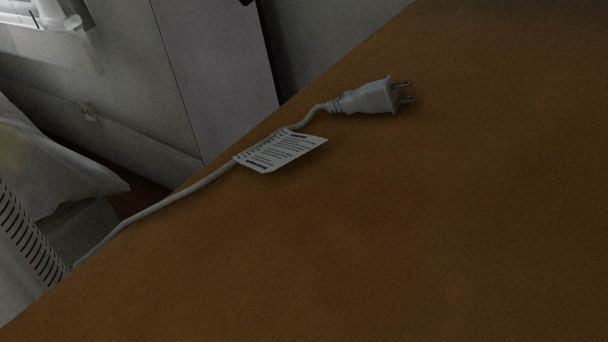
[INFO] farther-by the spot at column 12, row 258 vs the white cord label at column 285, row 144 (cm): 24.8
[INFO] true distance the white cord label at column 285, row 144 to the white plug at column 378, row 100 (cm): 7.6
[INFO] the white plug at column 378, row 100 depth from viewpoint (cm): 41.9
